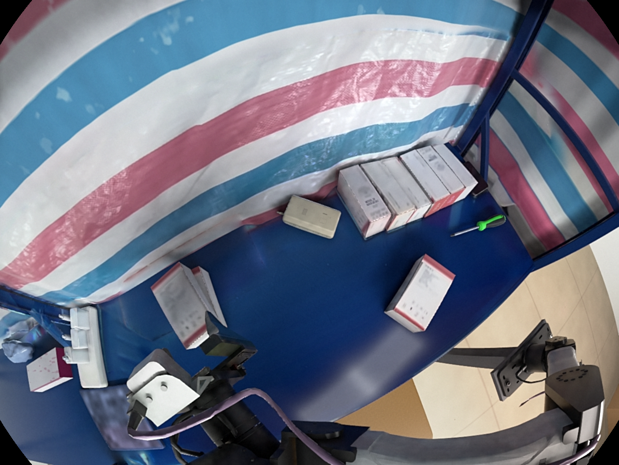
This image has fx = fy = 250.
Judging from the image, how far is the white power strip at (84, 320) from the white box at (435, 282)?
(1) 106.5 centimetres (2) 71.8 centimetres (3) 157.9 centimetres
=> 2
Depth reading at the white box at (435, 282)?
(1) 40.1 centimetres (2) 20.6 centimetres (3) 78.1 centimetres (4) 10.6 centimetres
=> 1
In this image, is the white power strip at (84, 320) over 20 centimetres away from the camera?
(1) Yes (2) No
=> 1
How much distance separates the camera from the spot at pixel (362, 387)?
(1) 60.1 centimetres (2) 37.4 centimetres
=> 2
Please verify whether the lens is less than 20 centimetres from the spot at pixel (414, 340).
(1) No (2) Yes
=> 1
what depth is the spot at pixel (114, 30) at
(1) 11.0 centimetres (2) 6.5 centimetres (3) 3.8 centimetres
=> 1
